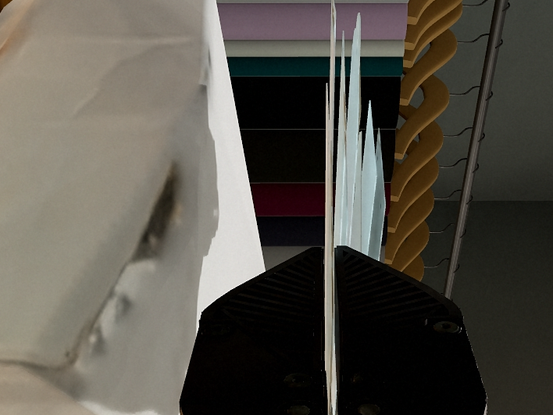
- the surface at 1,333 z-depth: 31.0 centimeters
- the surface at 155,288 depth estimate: 35.3 centimeters
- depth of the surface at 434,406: 13.4 centimeters
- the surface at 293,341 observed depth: 16.0 centimeters
